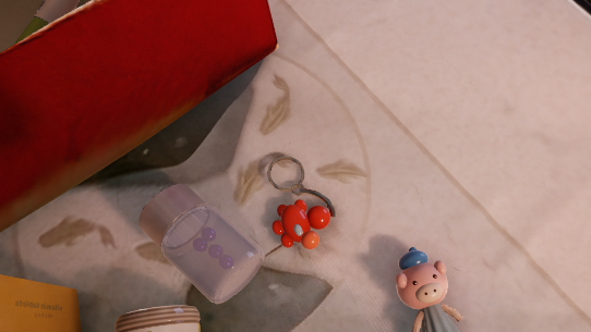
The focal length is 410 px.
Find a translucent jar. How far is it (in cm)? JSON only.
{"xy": [195, 247], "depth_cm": 22.6}
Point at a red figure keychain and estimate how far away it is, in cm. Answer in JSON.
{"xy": [294, 228], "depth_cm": 25.6}
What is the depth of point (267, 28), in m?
0.29
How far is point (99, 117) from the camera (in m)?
0.25
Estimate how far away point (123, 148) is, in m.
0.28
